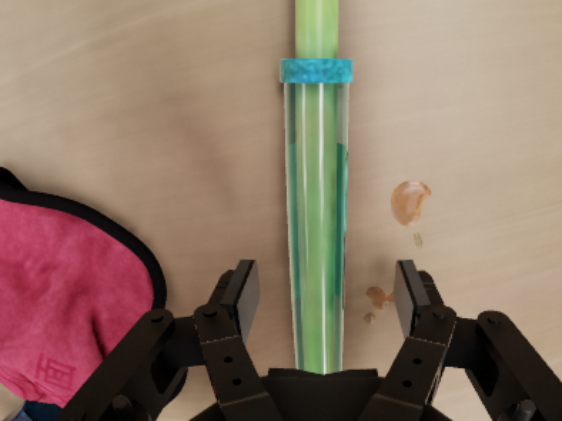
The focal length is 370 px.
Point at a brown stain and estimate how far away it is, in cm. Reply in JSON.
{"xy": [410, 197], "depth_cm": 18.4}
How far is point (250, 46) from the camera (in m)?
0.164
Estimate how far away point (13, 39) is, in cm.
15.6
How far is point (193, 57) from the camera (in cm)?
16.5
